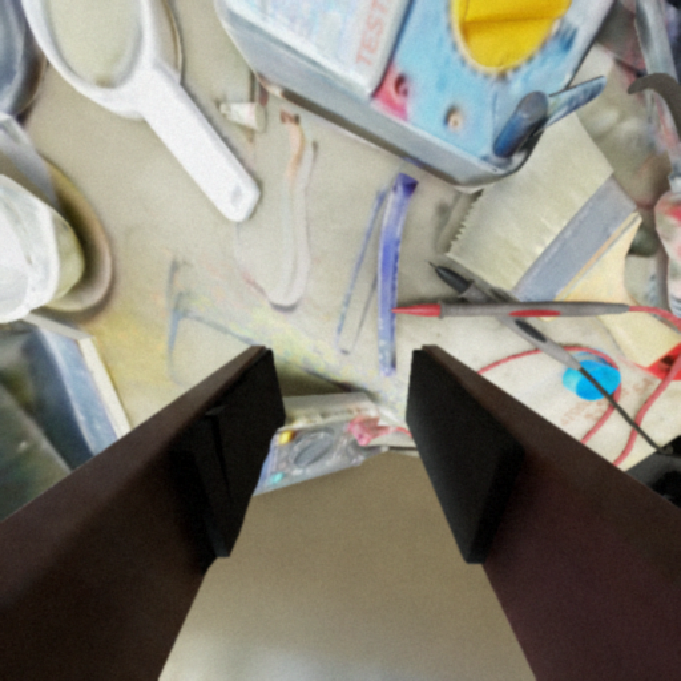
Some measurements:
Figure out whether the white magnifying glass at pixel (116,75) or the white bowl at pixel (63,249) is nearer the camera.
The white magnifying glass

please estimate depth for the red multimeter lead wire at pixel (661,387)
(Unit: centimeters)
Approximately 15.9 centimeters

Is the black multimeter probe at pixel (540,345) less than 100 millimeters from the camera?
No

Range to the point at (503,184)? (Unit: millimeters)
Approximately 122 millimeters

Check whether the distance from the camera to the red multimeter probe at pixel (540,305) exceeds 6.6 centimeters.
Yes

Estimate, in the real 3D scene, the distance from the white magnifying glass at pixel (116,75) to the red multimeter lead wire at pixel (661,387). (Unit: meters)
Approximately 0.419 meters

